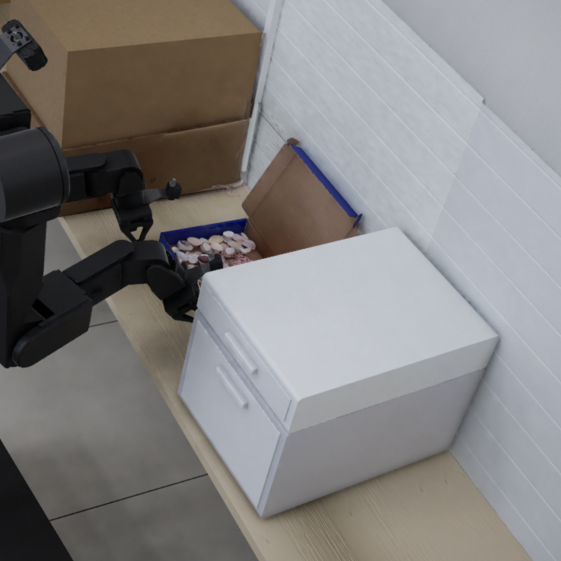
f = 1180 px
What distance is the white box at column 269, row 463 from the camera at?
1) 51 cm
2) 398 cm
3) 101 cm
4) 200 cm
4) 200 cm

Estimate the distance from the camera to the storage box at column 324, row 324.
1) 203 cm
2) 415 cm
1) 203 cm

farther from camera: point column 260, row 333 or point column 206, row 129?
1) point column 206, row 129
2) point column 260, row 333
1) point column 206, row 129

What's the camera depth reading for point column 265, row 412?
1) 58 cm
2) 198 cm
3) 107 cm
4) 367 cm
2) 198 cm

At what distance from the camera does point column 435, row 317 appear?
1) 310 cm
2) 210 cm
2) 210 cm

